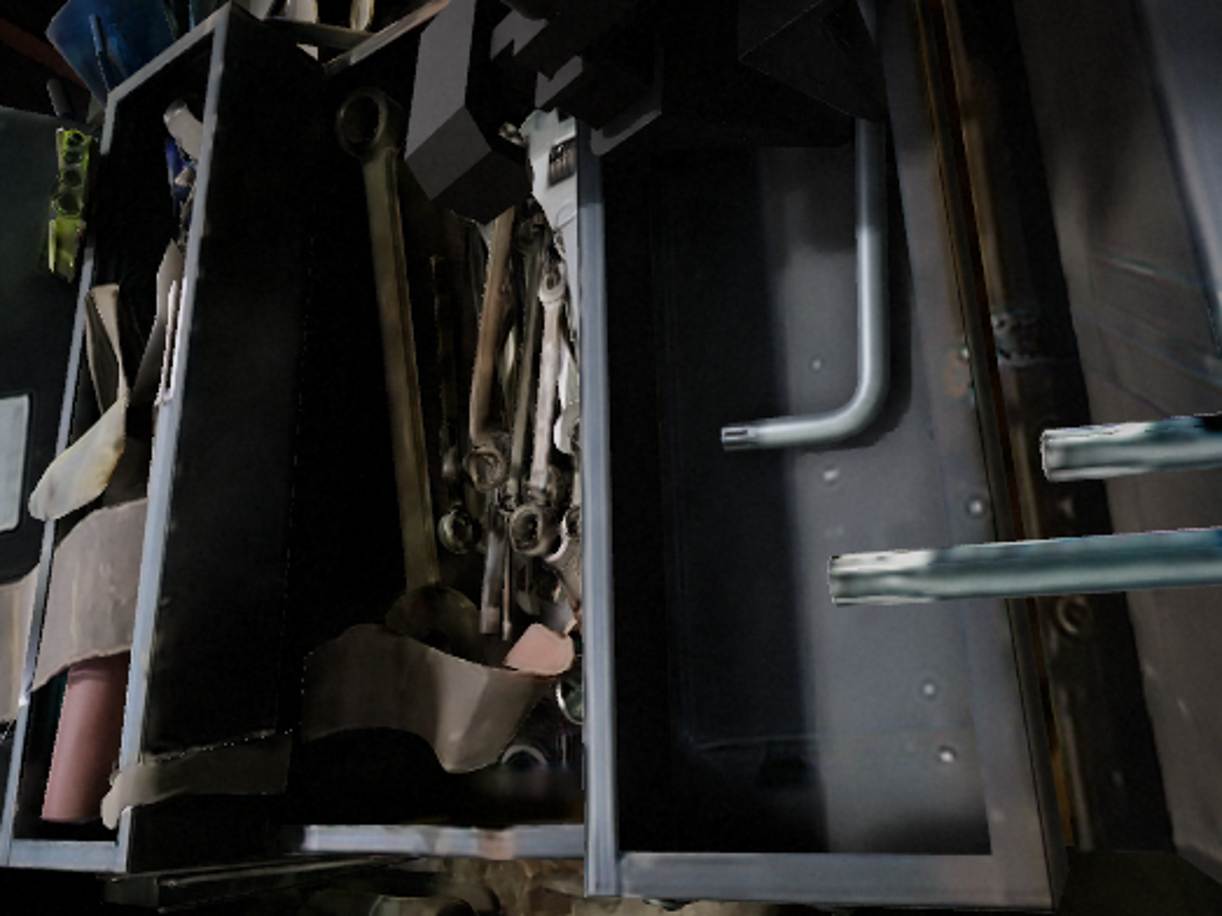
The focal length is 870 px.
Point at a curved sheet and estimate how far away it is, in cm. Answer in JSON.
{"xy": [365, 685], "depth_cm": 35.0}
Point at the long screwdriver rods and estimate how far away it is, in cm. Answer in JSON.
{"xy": [921, 578], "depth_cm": 10.2}
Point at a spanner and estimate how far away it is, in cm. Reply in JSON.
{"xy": [377, 162], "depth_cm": 41.8}
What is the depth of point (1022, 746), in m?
0.164
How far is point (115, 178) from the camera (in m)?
0.414
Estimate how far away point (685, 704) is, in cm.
24.4
